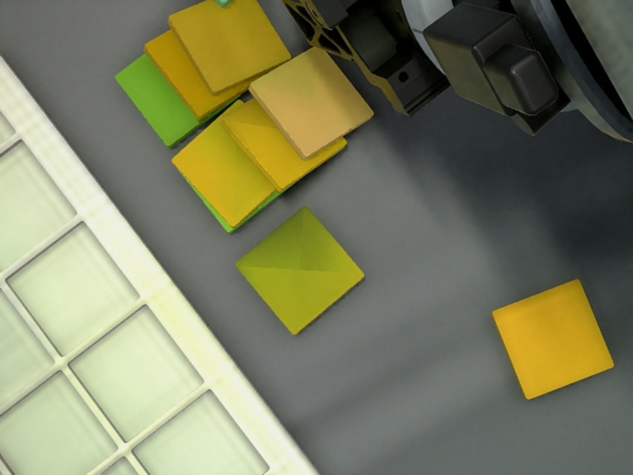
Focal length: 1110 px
Could you estimate how far pixel 248,402 is from the camera? Measure in centimeters. No need to be exact. Don't use digits. -> Thirty-one centimetres.
What's the depth to pixel 522,101? Measure in centimeters. No need to be exact. Don't use digits. -> Eighteen centimetres.
Depth comparison between pixel 416,110 and pixel 629,432: which is farther? -> Pixel 629,432.
Please tell me the depth of pixel 274,43 as seen from the camera. Measure in centimeters. No need to be exact. Don't use digits. -> Thirty-two centimetres.
From where this photo was taken, how far away is pixel 11,63? Measure in centimeters. No need to be exact. Don't use digits. -> Thirty-three centimetres.
Give me the direct distance from pixel 416,110 to pixel 389,312. Measure in centimeters. No need to be exact. Don't use digits. -> Nine centimetres.
